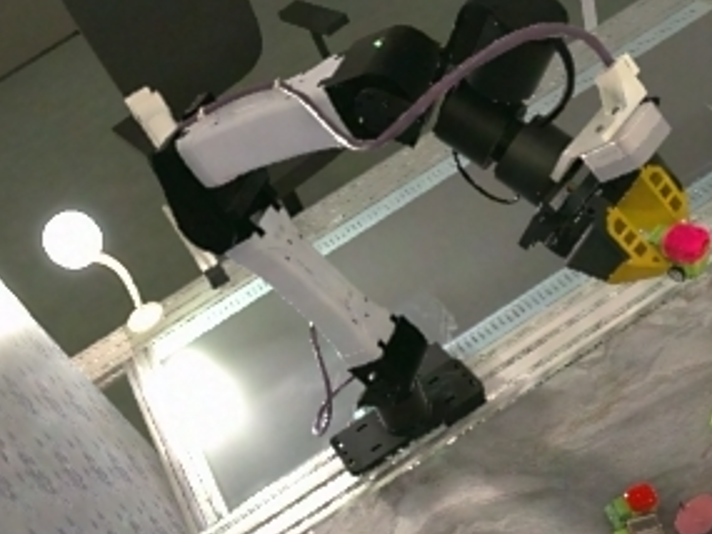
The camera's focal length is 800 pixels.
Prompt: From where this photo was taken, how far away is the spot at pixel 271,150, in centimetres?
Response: 71.1 centimeters

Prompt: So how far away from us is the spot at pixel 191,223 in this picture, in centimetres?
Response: 79.4 centimeters

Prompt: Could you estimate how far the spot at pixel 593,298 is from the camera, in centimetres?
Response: 105.9 centimeters

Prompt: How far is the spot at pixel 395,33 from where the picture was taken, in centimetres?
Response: 63.9 centimeters

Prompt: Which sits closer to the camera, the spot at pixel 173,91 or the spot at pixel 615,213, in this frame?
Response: the spot at pixel 615,213

